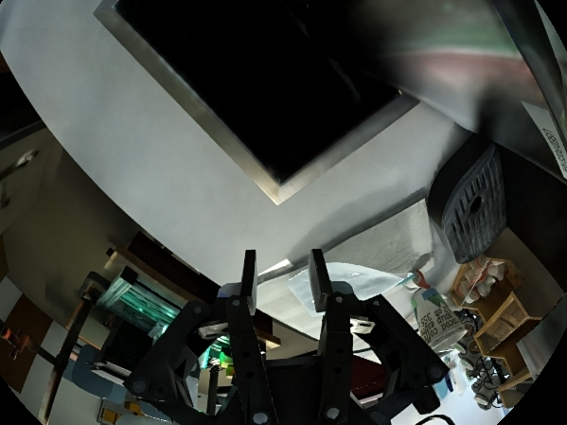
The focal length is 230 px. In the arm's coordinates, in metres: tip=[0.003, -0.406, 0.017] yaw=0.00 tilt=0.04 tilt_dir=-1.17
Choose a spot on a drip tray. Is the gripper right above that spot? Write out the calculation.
Drip tray: pixel (446, 173)
Going straight down, the gripper lands at: (277, 190)
Offset right in the picture ≈ 0.195 m
Offset up in the picture ≈ 0.028 m
Picture right, in the arm's axes = (cos(yaw), sin(yaw)) = (cos(0.00), sin(0.00)) = (1.000, 0.000)
Picture up, in the arm's axes = (-sin(yaw), cos(yaw)) = (0.000, 1.000)
Move = offset right × picture right + offset up × picture up = 0.195 × (1.000, 0.000) + 0.028 × (0.000, 1.000) = (0.195, 0.028) m
Goal = tip + move = (0.003, -0.406) + (0.195, 0.028) = (0.198, -0.378) m
Distance to move = √(0.195² + 0.028²) = 0.197 m
Lined up (within 0.02 m)? 0.197 ≥ 0.02, so no
